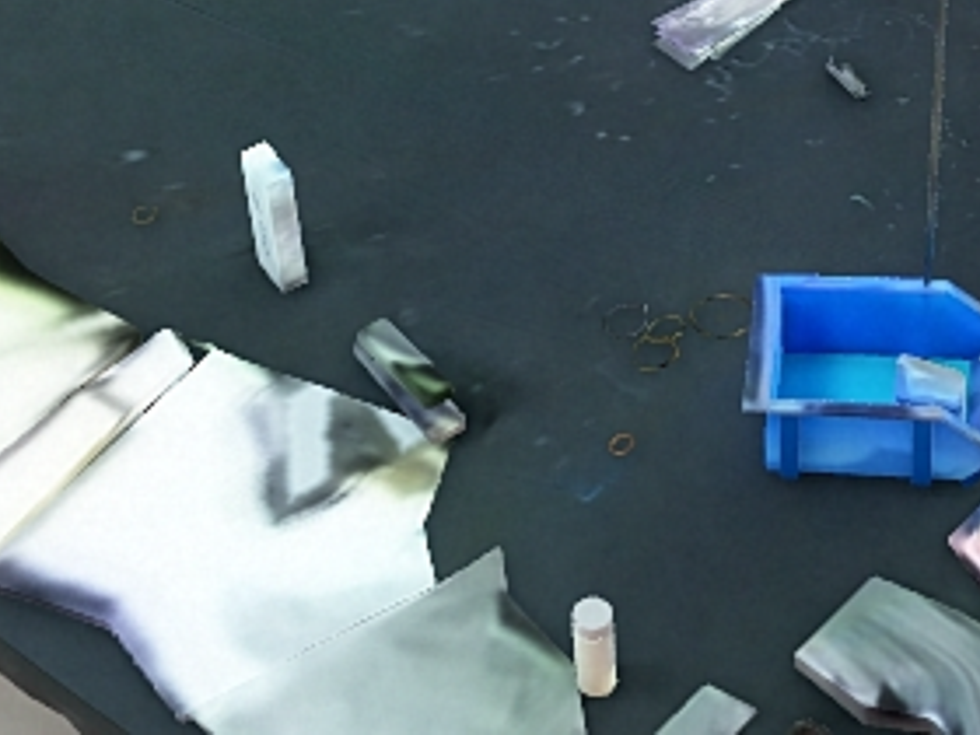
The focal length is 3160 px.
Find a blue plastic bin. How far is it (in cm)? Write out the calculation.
Location: (803, 372)
Edges: (875, 475), (886, 276)
Size in pixels = √((886 - 875)² + (475 - 276)²) = 199 px
Physical size ≈ 14.7 cm
Distance = focal length × physical size / size in pixels = 3160 × 14.7 / 199 = 233.4 cm
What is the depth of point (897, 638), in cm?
218.4
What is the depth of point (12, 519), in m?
2.270
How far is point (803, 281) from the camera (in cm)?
234.4
